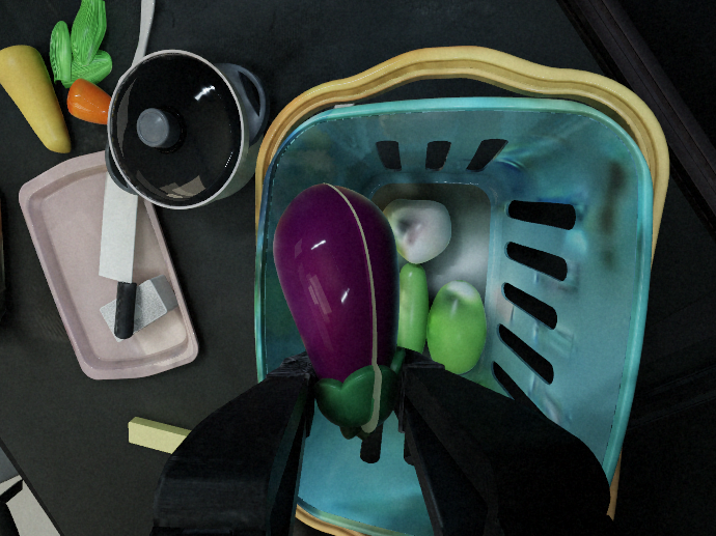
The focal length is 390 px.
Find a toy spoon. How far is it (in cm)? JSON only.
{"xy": [146, 18], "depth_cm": 33.4}
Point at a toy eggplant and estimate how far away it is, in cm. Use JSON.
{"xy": [357, 378], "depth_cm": 10.9}
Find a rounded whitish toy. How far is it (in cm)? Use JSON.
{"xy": [414, 241], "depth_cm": 27.1}
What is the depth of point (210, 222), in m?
0.360
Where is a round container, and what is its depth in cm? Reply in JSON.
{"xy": [255, 127], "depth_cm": 28.4}
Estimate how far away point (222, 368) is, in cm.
38.5
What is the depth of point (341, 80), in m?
0.191
